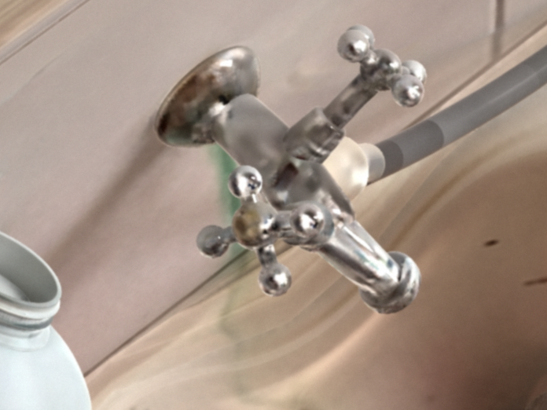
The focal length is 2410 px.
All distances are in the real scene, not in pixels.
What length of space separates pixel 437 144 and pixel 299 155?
0.147 m

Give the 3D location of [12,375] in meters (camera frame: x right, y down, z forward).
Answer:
(-0.092, 0.060, 0.852)

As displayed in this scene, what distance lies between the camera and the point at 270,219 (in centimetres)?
93.1

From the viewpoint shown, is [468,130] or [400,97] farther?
[468,130]

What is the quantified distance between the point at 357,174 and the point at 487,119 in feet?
0.439

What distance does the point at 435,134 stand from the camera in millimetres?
1110

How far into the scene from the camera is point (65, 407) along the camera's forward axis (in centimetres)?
87.1

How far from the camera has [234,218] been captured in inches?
36.81

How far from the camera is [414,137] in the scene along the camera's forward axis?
3.606 ft

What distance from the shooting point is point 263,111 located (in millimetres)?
994

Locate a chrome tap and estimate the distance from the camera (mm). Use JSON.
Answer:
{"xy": [220, 91], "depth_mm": 992}

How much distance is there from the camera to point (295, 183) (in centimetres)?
97.6

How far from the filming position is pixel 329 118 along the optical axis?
0.979 meters

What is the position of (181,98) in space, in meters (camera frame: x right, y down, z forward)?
(-0.038, -0.044, 0.989)

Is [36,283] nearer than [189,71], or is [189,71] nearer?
[36,283]

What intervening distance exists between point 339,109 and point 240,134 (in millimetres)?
43

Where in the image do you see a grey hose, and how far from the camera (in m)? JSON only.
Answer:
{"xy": [442, 123], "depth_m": 1.117}

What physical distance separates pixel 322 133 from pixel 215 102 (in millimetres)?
48

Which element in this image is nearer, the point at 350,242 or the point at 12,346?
the point at 12,346
